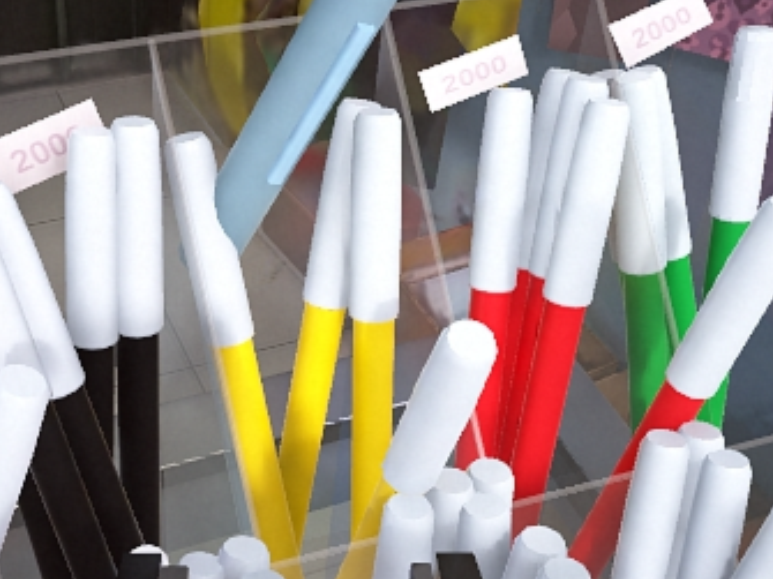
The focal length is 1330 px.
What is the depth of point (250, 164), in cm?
23.1
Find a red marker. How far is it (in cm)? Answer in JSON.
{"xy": [691, 379], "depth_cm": 23.7}
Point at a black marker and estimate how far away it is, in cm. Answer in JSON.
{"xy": [72, 404], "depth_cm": 24.2}
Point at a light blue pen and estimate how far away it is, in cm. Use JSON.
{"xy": [305, 93], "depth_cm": 21.5}
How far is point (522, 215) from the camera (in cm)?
26.6
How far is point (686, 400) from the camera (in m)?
0.240
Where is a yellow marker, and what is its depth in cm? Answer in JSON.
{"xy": [303, 418], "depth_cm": 26.8}
